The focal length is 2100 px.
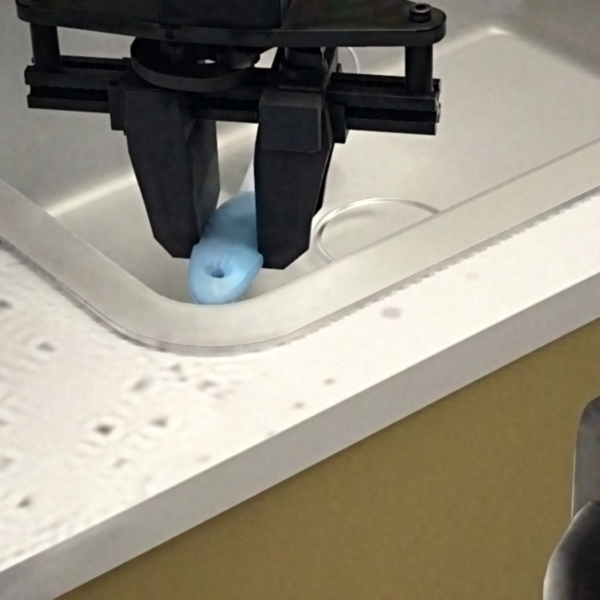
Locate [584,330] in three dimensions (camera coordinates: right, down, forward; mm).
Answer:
(59, 6, 437)

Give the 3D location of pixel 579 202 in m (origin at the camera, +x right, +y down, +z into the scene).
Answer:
(0.060, -0.021, 0.451)

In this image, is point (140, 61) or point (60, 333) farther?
point (140, 61)

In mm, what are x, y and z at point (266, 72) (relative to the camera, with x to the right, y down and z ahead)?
(-8, -54, 498)

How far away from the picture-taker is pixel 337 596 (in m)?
0.426

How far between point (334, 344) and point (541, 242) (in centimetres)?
5.6

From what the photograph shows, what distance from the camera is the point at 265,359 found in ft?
1.336

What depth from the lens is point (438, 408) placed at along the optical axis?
418mm

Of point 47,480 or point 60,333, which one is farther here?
point 60,333

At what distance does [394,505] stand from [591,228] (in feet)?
0.241

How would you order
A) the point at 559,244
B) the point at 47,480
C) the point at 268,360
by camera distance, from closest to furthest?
the point at 47,480
the point at 268,360
the point at 559,244

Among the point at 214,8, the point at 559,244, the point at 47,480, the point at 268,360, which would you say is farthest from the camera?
the point at 214,8

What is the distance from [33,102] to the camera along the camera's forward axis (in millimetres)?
506

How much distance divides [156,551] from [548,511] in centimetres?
10.9

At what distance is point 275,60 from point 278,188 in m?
0.030

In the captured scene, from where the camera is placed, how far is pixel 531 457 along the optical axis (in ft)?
1.463

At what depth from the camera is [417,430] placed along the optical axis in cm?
41.7

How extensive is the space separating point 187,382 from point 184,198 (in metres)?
0.111

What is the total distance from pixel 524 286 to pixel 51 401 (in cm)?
9.9

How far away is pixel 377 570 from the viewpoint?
43.0cm

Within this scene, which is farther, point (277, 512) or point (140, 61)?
point (140, 61)

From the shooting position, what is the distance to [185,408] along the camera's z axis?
39.5cm

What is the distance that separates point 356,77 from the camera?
495mm
